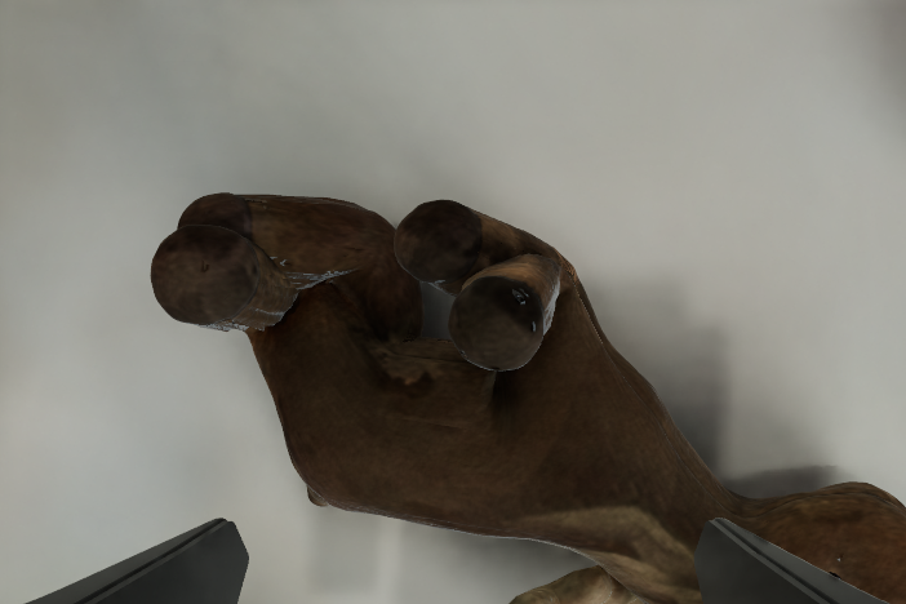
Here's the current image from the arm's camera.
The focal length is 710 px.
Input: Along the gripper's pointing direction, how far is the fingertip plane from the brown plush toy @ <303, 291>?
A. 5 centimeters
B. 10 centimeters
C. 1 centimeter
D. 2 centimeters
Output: B
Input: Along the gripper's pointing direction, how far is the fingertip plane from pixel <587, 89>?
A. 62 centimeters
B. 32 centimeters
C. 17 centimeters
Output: C
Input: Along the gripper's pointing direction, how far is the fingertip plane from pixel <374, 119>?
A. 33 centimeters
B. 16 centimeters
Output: B
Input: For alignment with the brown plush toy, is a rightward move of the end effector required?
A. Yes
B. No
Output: B
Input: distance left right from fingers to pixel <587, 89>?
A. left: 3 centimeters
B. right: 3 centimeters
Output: B
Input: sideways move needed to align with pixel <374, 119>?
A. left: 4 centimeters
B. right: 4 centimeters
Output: A
